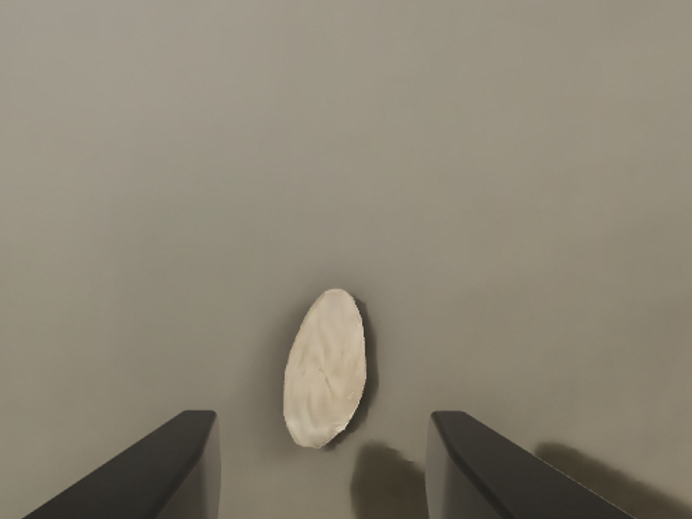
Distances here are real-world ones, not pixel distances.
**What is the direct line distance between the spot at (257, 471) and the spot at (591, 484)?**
5.4 centimeters

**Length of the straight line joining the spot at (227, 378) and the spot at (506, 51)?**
6.7 centimeters

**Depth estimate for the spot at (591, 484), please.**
14.8 centimeters

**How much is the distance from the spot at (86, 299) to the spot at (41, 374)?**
1.5 centimeters

